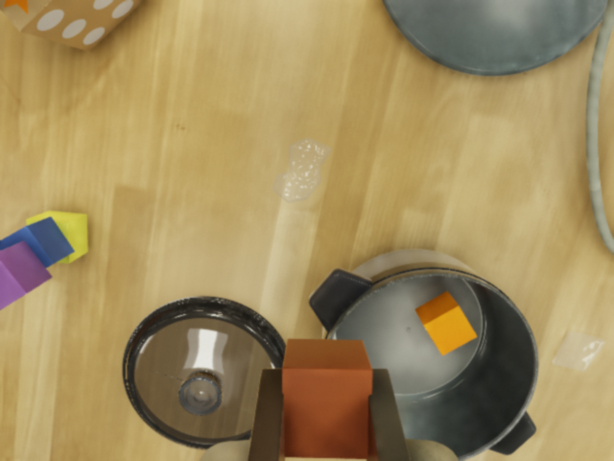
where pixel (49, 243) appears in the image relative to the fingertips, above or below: above
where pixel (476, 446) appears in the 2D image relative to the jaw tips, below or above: below
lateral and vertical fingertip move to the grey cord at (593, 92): right 156 mm, up 84 mm
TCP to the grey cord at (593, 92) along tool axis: 154 mm
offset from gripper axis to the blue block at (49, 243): left 153 mm, up 2 mm
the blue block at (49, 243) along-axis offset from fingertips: 131 mm
